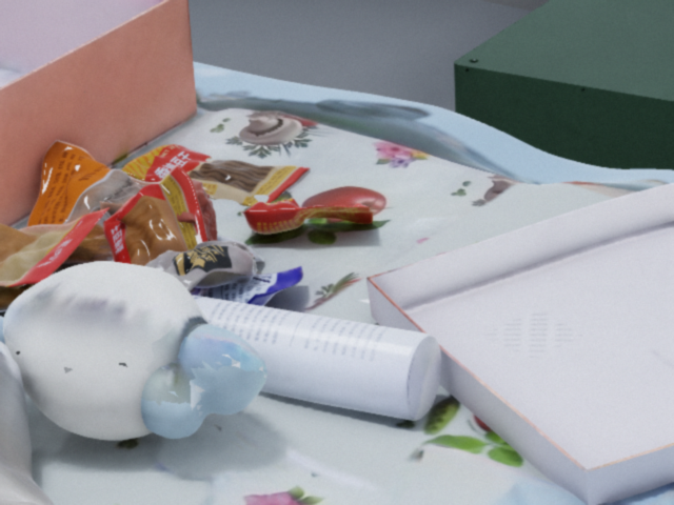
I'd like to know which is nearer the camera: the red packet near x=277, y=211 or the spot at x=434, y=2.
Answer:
the red packet near x=277, y=211
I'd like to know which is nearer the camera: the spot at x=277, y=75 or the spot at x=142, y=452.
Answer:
the spot at x=142, y=452
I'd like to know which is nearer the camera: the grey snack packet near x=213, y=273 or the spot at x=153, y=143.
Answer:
the grey snack packet near x=213, y=273
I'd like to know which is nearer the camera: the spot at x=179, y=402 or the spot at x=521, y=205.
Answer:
the spot at x=179, y=402
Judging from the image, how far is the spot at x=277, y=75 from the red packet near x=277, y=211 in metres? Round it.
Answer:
approximately 1.7m
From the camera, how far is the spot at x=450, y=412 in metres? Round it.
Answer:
approximately 1.4m
